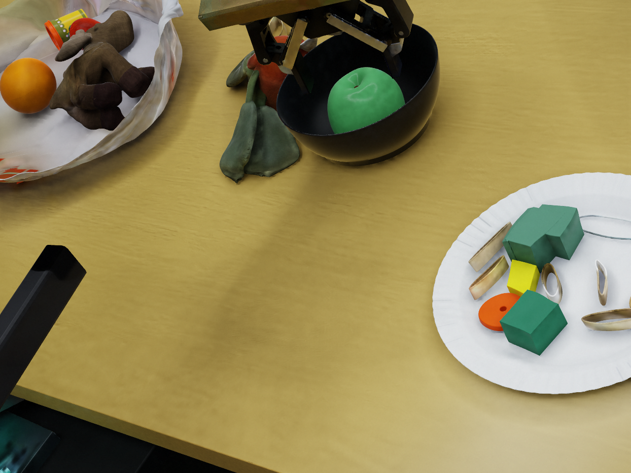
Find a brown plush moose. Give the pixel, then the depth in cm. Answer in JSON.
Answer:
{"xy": [86, 98], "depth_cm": 125.6}

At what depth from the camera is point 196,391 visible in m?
0.930

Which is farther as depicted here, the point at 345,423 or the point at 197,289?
the point at 197,289

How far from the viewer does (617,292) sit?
2.689 ft

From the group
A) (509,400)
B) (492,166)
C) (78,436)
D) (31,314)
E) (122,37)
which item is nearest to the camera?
(31,314)

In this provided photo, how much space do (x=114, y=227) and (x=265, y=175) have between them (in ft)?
0.599

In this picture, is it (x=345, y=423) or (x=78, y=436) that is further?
(x=78, y=436)

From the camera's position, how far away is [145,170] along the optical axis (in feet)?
3.931

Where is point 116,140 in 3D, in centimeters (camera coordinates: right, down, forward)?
(-22.8, -11.0, 120.9)

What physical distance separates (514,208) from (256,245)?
0.862 ft

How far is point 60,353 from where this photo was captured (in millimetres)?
1040

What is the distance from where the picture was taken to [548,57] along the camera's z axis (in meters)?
1.050

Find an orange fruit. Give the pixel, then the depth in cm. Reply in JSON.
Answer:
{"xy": [30, 85], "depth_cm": 133.9}

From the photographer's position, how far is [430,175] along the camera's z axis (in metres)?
1.001

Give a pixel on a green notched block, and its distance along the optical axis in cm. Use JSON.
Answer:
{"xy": [556, 235], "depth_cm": 83.6}

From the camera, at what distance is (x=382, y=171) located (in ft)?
3.388

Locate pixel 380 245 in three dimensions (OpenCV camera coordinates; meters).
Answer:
(0.059, 0.008, 0.963)

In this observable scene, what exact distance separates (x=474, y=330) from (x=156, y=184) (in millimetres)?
467

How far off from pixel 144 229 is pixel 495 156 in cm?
38.3

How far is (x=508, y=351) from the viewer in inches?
32.34
